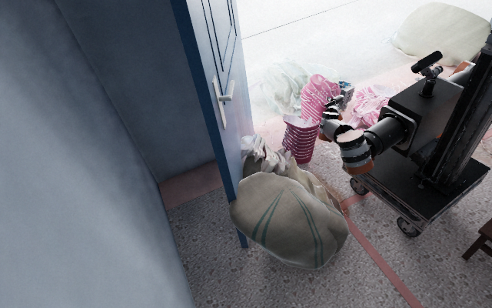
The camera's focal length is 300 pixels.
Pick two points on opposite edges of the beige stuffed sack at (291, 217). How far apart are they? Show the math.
Real size ≈ 69.9 cm
Edges: (243, 167), (330, 259)
Apparent size = √((330 - 243)² + (259 - 167)²) = 127 px
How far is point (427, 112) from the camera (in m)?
1.354
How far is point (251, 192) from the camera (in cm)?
148.9
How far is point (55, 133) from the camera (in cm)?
71.2
